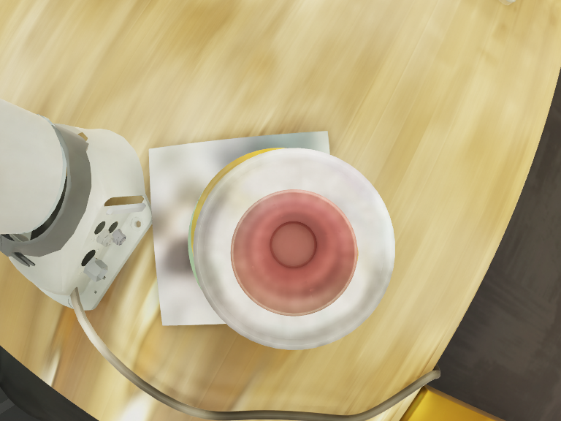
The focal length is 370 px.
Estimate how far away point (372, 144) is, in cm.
40.3
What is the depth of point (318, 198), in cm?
25.4
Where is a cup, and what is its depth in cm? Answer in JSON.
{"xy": [304, 245], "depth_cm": 37.8}
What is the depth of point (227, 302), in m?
0.332
